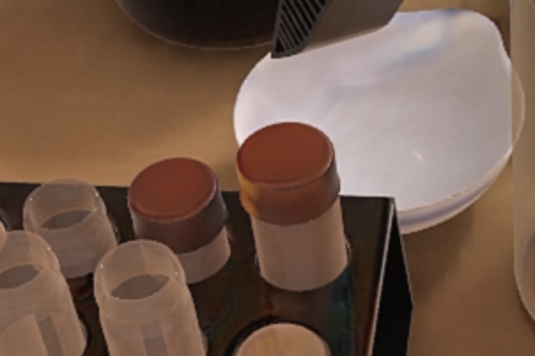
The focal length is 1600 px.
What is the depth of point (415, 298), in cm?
60.9
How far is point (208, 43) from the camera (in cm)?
72.2
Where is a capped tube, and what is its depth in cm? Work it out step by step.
Position in the image: (287, 264)
Edges: (258, 255), (345, 239)
Size in pixels = √((345 − 258)² + (255 − 239)²) = 88 px
Real size ≈ 2.8 cm
Distance from the camera = focal length × real size / size in pixels = 1600 × 2.8 / 88 = 50.9 cm
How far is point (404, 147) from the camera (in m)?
0.661
